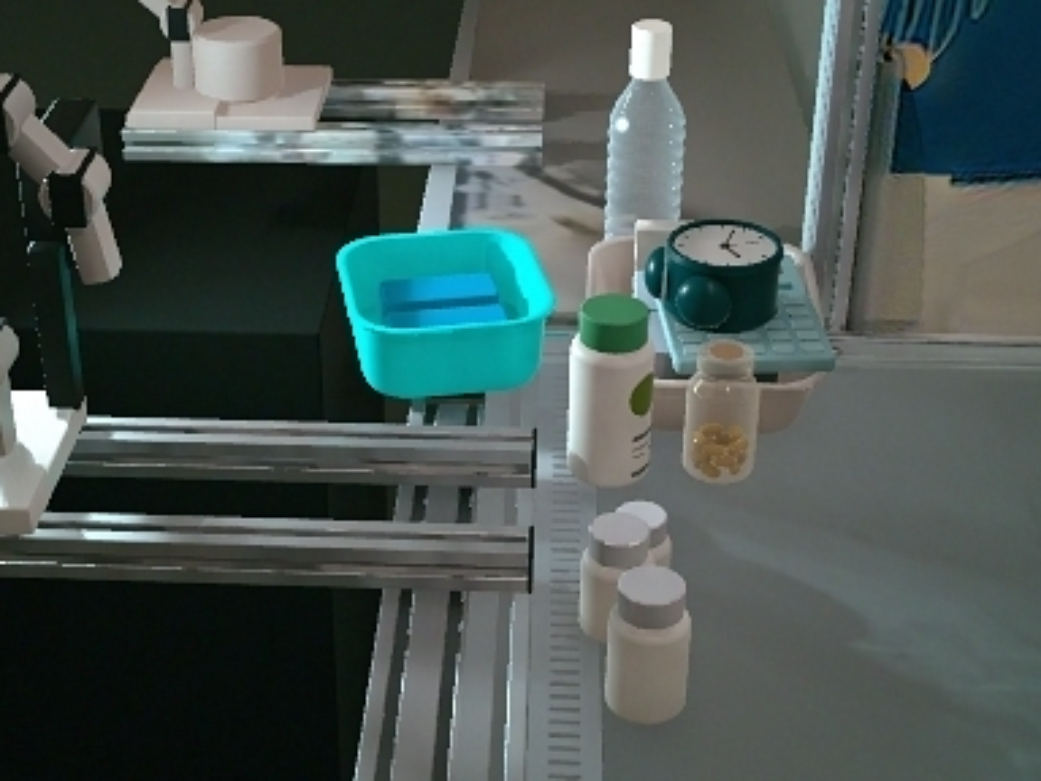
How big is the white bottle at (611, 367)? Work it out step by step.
Physical size ≈ 12.8 cm
Opposite edges: (608, 487), (614, 293)
Size in the image = √((614 − 608)² + (487 − 293)²) = 194 px
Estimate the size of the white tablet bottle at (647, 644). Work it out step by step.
Physical size ≈ 8.7 cm
Opposite edges: (644, 723), (652, 564)
Size in the image = √((652 − 644)² + (723 − 564)²) = 159 px
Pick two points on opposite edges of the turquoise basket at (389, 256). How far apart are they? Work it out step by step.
Physical size ≈ 14.4 cm
Opposite edges: (353, 320), (555, 303)
Size in the image = √((555 − 353)² + (320 − 303)²) = 203 px
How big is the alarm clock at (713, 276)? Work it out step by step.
Physical size ≈ 8.9 cm
Opposite edges: (645, 276), (777, 276)
Size in the image = 777 − 645 = 132 px
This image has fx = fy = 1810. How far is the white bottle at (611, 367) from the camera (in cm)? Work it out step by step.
Depth = focal length × physical size / size in the image = 1810 × 12.8 / 194 = 119.4 cm
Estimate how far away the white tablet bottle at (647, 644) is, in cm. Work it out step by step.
Depth = focal length × physical size / size in the image = 1810 × 8.7 / 159 = 99.0 cm
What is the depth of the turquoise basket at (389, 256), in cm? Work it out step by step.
Depth = focal length × physical size / size in the image = 1810 × 14.4 / 203 = 128.4 cm
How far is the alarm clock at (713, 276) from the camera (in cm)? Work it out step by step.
Depth = focal length × physical size / size in the image = 1810 × 8.9 / 132 = 122.0 cm
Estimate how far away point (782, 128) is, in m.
1.733
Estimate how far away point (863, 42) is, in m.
1.274
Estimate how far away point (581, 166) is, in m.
1.659
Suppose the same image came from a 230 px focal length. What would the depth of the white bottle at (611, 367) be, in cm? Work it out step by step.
Depth = focal length × physical size / size in the image = 230 × 12.8 / 194 = 15.2 cm
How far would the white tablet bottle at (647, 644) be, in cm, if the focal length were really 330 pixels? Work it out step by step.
Depth = focal length × physical size / size in the image = 330 × 8.7 / 159 = 18.1 cm
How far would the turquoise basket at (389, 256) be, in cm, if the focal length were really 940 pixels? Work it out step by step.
Depth = focal length × physical size / size in the image = 940 × 14.4 / 203 = 66.7 cm
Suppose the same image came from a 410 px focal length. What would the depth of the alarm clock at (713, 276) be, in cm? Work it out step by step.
Depth = focal length × physical size / size in the image = 410 × 8.9 / 132 = 27.6 cm
